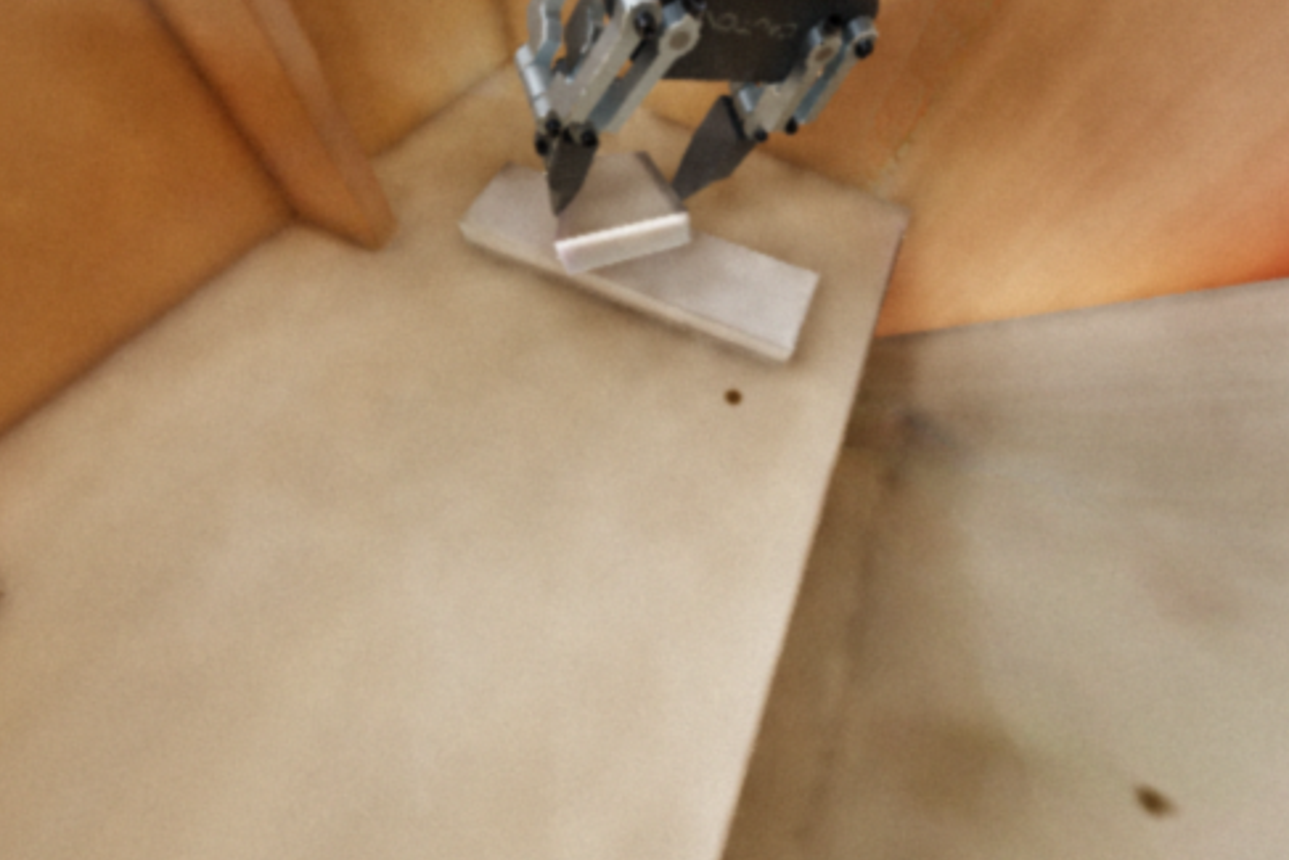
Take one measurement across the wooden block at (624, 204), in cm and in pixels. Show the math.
True span ≈ 5.6 cm
Edges: (558, 222), (674, 191)
Apparent span = sqrt((674 - 558)^2 + (222 - 191)^2) = 120 px
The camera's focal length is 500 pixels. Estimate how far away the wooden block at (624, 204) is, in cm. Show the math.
Depth = focal length * true span / apparent span = 500 * 5.6 / 120 = 23.3 cm
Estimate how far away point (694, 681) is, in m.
0.173
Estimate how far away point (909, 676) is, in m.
0.245
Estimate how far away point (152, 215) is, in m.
0.201
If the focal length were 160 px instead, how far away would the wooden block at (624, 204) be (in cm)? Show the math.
Depth = focal length * true span / apparent span = 160 * 5.6 / 120 = 7.5 cm
